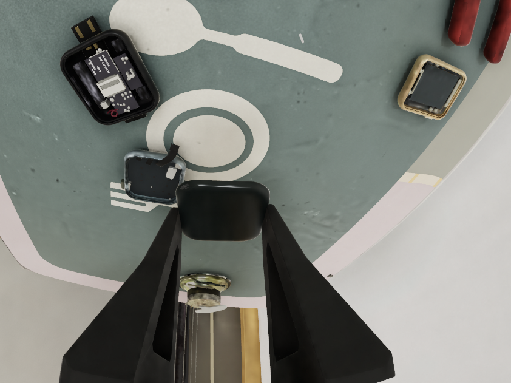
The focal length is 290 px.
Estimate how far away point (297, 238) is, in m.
0.249
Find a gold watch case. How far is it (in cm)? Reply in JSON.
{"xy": [429, 96], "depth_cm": 12.9}
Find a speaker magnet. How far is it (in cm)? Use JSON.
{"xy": [192, 283], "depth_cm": 30.2}
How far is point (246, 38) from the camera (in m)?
0.123
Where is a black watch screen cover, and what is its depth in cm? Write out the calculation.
Position in the image: (223, 205)
Opposite edges: (178, 209), (265, 211)
Span in the image = sqrt((265 - 178)^2 + (211 - 209)^2) = 87 px
True span: about 3.5 cm
Distance = focal length * true span / span in the image = 290 * 3.5 / 87 = 11.7 cm
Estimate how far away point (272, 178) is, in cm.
19.0
